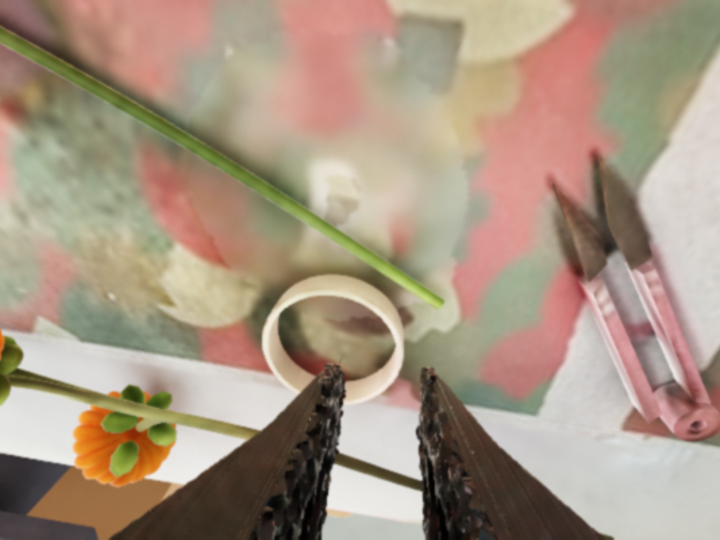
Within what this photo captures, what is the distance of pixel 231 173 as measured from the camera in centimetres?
10.7

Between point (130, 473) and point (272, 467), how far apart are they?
0.114m

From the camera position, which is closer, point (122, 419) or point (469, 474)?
point (469, 474)

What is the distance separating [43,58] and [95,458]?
12.6 centimetres

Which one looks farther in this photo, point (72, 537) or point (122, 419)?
point (72, 537)

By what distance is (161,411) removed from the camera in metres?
0.123

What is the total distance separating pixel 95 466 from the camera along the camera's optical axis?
12.6 centimetres

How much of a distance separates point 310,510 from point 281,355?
6.4 cm

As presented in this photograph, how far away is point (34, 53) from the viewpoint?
0.327ft

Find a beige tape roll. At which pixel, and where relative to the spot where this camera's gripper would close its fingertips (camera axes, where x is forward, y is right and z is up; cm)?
(384, 309), offset (1.6, 0.2, 2.0)

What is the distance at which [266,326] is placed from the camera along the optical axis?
0.121 meters

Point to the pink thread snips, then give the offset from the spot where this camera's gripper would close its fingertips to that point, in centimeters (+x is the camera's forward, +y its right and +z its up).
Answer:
(685,401), offset (1.9, 10.6, -1.3)

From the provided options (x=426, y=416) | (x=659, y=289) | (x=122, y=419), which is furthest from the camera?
(x=122, y=419)

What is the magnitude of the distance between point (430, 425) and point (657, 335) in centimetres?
9.4

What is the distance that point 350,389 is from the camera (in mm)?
137

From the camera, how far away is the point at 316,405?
7.2 cm

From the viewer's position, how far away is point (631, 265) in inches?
4.05

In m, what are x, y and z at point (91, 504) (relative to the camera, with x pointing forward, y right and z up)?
(1.043, -0.772, -0.675)

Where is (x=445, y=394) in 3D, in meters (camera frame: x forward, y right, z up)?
(0.080, 0.019, -0.028)
